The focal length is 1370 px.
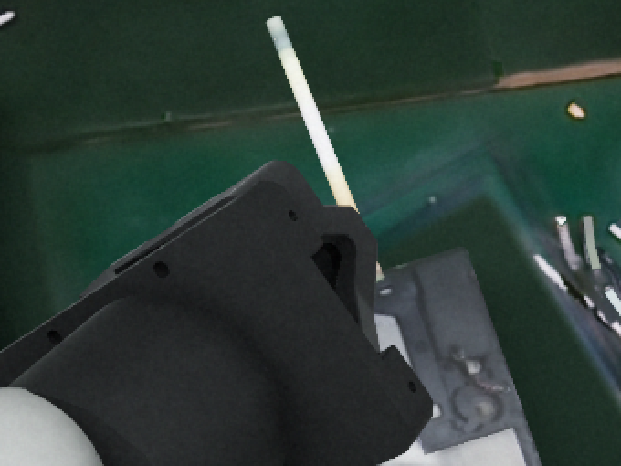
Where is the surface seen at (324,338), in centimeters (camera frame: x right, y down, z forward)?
(0.3, 2.2, 29.0)

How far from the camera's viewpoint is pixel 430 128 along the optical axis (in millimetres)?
588

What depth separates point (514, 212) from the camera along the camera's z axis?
0.581m

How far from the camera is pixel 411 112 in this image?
59.0 cm

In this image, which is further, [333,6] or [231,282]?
[333,6]

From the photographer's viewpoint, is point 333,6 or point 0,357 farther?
point 333,6

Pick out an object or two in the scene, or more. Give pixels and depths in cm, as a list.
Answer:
- white stick [305, 95]: 40.3 cm

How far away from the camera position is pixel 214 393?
0.284m

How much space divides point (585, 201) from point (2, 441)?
1.225 ft

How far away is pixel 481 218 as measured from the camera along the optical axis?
58.0 cm

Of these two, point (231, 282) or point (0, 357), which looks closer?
point (231, 282)

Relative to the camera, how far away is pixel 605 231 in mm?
580

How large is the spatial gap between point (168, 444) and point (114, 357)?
0.95 inches

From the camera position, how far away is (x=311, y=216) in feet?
0.997

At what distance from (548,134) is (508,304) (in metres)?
0.076

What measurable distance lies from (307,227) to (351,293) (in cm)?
7.5

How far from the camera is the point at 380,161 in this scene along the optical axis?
0.585 m

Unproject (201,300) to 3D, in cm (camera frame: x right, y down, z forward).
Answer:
(-2.4, 1.5, 30.0)
